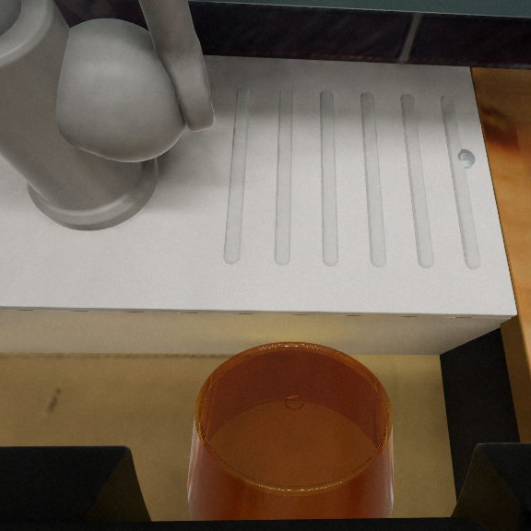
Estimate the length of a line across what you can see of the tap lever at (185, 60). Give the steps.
Real size: about 1.1 cm
Opposite edges: (164, 67), (202, 55)
Apparent size = sqrt((202 - 164)^2 + (67 - 55)^2) = 40 px
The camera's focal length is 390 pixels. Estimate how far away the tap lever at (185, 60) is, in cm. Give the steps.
Distance = focal length * real size / apparent size = 390 * 1.1 / 40 = 10.7 cm
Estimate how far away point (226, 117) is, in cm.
17.7
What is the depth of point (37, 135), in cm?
11.1
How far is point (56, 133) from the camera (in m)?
0.114
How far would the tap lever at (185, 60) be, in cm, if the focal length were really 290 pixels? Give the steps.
Distance = focal length * real size / apparent size = 290 * 1.1 / 40 = 8.0 cm
